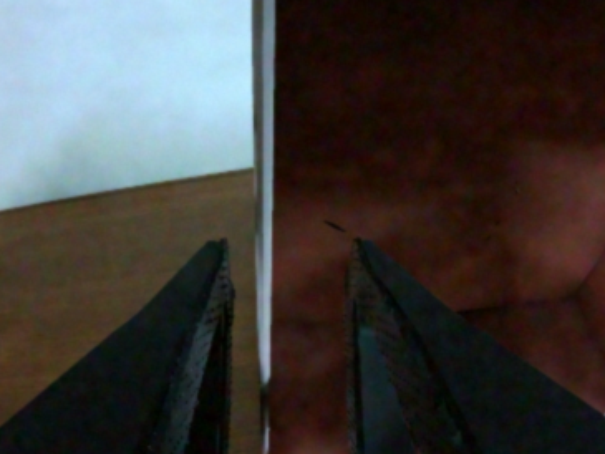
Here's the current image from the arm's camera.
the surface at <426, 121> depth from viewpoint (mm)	135
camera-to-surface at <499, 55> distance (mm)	119
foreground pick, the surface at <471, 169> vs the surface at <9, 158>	surface at <471, 169>
